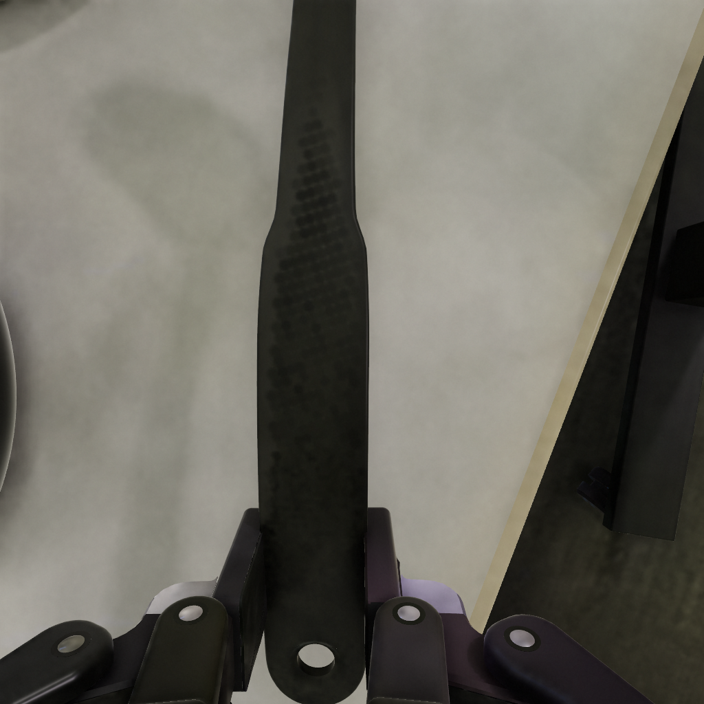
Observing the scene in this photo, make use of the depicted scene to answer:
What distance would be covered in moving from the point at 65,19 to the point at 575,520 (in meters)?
0.69

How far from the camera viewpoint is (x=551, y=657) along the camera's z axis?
0.268 feet

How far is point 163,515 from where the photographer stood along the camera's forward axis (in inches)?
8.16

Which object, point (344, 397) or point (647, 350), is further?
point (647, 350)

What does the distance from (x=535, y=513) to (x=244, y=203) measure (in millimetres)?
590

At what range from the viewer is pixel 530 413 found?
210 millimetres

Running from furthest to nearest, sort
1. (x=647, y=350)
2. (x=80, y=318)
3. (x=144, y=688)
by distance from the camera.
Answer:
(x=647, y=350), (x=80, y=318), (x=144, y=688)

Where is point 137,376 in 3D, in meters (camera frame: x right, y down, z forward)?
(-0.084, 0.010, 0.206)

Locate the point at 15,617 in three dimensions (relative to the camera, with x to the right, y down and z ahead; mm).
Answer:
(-133, 105, 206)

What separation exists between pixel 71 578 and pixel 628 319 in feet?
2.15

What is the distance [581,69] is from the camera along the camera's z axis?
0.21 m

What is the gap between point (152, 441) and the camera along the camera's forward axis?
20.7 cm

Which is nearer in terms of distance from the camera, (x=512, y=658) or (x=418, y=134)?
(x=512, y=658)

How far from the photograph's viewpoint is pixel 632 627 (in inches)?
26.13

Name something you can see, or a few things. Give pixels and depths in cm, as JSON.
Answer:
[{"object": "black spoon", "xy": [331, 259], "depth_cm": 11.8}]

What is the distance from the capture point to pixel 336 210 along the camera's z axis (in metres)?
0.12

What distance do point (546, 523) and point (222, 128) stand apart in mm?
621

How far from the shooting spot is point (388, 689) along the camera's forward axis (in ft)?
0.25
